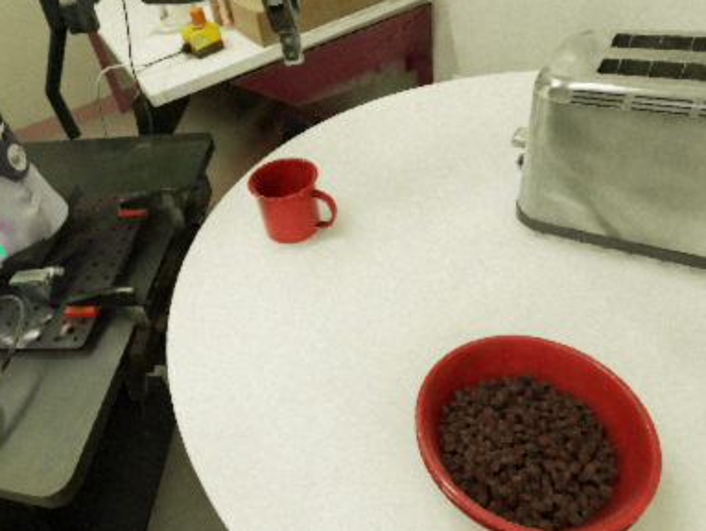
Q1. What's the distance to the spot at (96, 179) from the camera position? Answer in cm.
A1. 88.6 cm

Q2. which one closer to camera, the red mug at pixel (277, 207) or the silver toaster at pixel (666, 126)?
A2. the silver toaster

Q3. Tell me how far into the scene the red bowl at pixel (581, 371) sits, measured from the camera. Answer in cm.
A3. 45.4 cm

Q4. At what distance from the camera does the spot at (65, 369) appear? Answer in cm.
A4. 57.8 cm

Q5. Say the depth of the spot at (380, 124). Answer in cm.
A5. 88.9 cm

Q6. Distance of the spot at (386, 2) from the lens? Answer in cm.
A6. 132.5 cm

